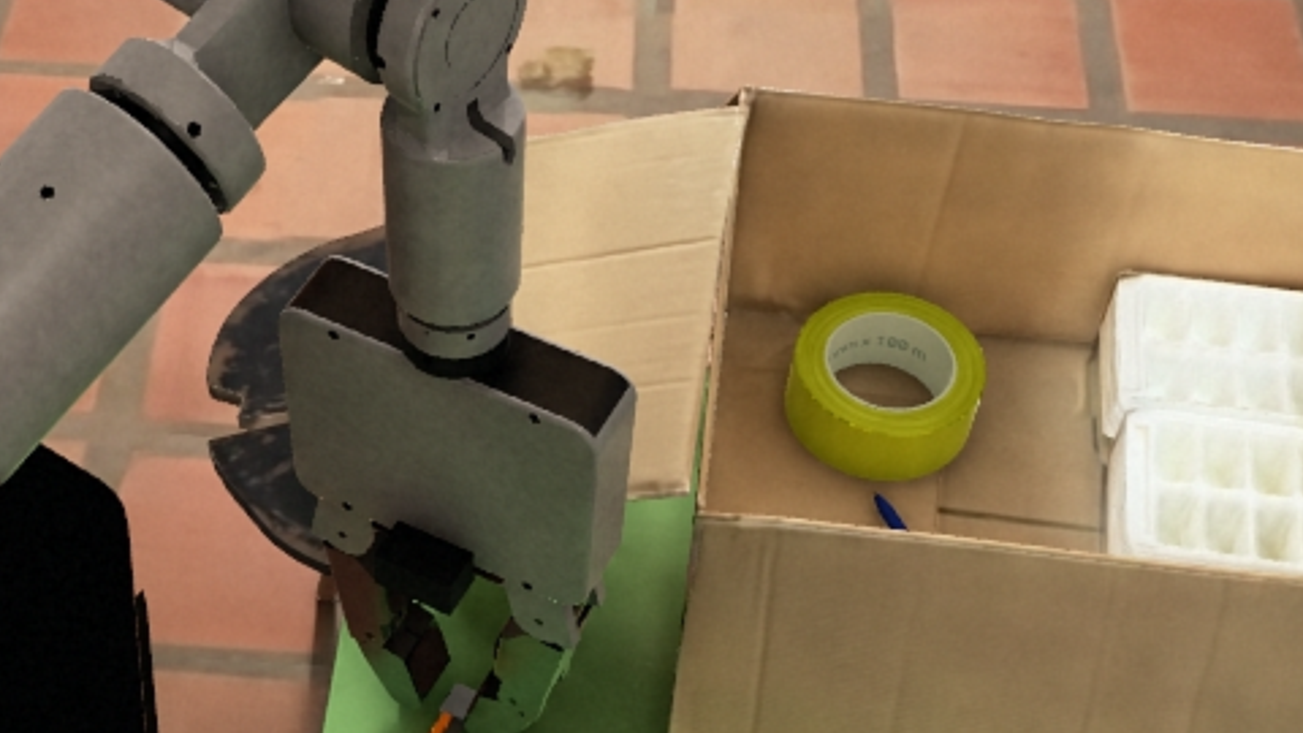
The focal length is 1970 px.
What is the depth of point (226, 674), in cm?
190.0
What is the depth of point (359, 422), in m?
0.870
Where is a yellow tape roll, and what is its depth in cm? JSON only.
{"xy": [916, 454], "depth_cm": 113.4}
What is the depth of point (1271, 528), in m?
1.088
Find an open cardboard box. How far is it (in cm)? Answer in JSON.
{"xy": [818, 620], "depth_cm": 94.8}
